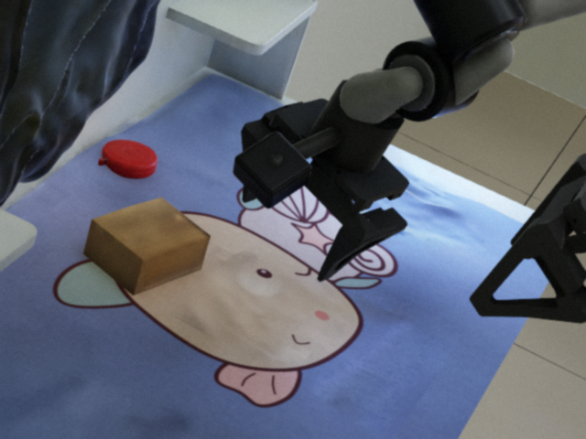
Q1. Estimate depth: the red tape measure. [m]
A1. ~1.42 m.

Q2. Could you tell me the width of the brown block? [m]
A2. ~0.10 m.

